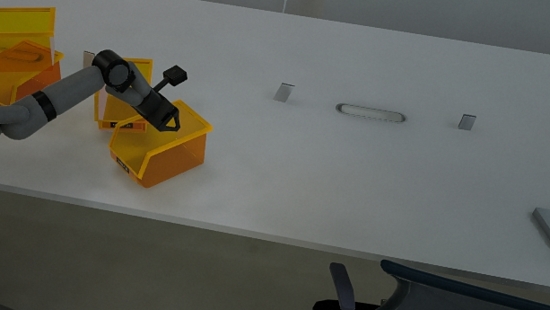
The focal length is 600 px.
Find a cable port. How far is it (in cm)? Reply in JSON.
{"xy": [375, 114], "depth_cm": 188.7}
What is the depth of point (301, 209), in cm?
154.1
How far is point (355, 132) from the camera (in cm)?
181.0
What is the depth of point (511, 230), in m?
1.544
